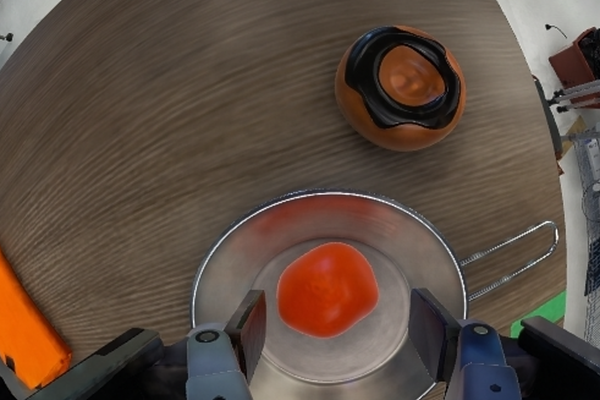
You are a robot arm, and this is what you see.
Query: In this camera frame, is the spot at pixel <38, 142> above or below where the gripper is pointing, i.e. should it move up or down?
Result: up
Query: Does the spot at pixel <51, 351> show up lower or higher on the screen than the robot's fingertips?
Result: lower
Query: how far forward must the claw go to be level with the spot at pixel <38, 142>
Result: 1.9 cm
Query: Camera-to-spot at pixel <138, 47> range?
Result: 11.2 cm
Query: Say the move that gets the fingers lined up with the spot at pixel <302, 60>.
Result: 1.7 cm to the left; 11.7 cm up
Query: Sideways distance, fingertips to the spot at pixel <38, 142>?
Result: 22.0 cm to the left
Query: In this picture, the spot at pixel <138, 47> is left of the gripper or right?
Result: left
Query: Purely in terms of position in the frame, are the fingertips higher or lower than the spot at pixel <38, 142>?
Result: lower
